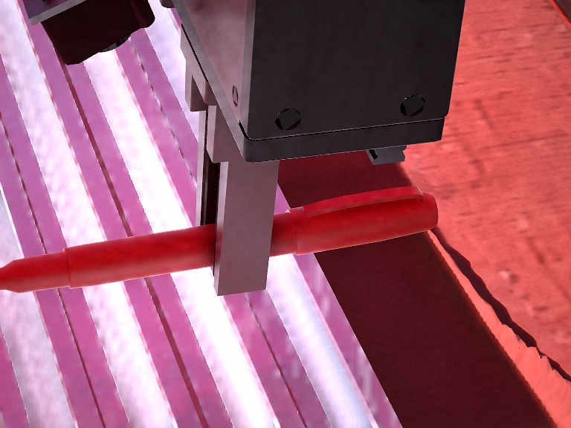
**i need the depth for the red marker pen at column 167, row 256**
474 mm.

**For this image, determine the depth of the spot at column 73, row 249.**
471 mm.

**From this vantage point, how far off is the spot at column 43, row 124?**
605 mm.

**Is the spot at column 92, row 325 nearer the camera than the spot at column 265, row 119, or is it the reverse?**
The spot at column 265, row 119.

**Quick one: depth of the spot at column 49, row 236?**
539 mm.

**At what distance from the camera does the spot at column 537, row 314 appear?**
601 mm.

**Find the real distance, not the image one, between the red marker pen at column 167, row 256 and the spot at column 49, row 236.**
76 mm.

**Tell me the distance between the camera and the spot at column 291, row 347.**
506 mm.

